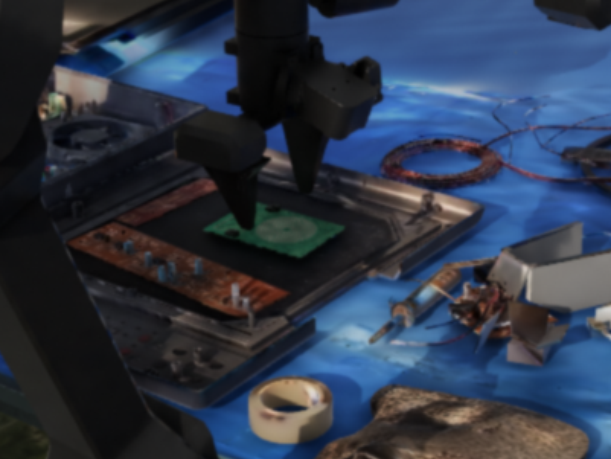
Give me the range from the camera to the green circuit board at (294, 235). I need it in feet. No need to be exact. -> 4
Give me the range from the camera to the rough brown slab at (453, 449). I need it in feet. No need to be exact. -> 3
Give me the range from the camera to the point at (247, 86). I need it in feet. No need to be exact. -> 4
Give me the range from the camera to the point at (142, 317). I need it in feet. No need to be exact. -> 4
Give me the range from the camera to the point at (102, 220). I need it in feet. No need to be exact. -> 4
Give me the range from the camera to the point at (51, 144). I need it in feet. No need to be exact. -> 5
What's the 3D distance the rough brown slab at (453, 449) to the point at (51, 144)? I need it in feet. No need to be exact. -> 2
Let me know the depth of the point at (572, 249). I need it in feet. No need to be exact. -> 4
